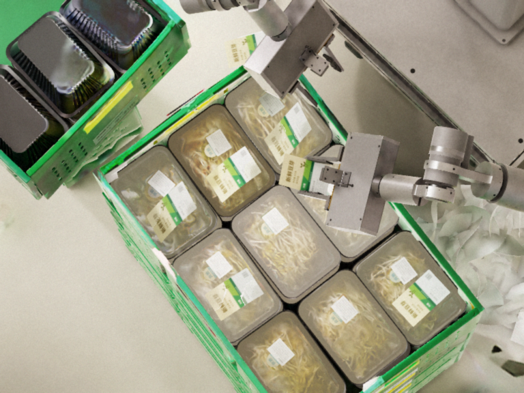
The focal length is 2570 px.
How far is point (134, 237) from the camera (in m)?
4.66
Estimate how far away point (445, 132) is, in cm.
419.6
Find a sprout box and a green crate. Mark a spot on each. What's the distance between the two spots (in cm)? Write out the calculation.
Sprout box: at (205, 136), depth ≈ 456.2 cm
Green crate: at (66, 164), depth ≈ 467.3 cm
Offset in the image plane ≈ 26.4 cm
Depth offset = 467.3 - 456.2 = 11.1 cm
Straight-line distance = √(offset in the image plane² + depth offset²) = √(26.4² + 11.1²) = 28.6 cm
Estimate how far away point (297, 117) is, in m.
4.57
